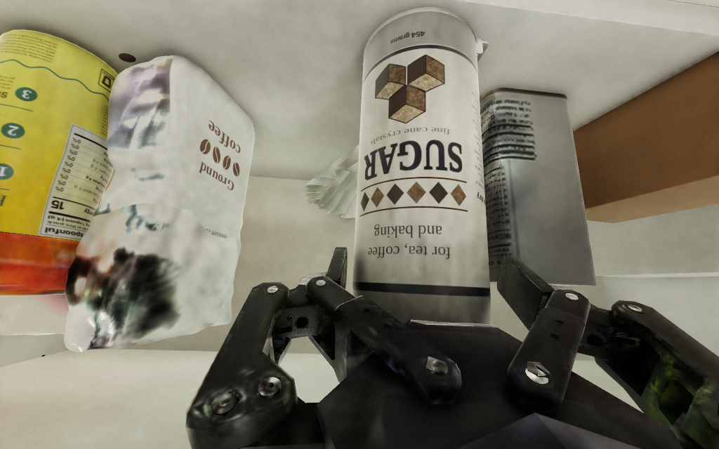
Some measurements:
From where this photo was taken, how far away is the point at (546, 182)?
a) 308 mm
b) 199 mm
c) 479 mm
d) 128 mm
b
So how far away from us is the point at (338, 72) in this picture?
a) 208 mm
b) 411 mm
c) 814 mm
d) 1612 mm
a
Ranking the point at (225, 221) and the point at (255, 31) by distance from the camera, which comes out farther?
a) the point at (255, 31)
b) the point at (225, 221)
b
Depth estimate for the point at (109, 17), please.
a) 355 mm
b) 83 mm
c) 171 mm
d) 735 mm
c
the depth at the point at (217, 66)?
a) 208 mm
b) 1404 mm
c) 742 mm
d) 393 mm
a
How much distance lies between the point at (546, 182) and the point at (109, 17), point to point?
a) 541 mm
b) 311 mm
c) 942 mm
b
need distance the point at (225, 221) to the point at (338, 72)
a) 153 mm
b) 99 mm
a
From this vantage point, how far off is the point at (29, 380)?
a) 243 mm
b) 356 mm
a
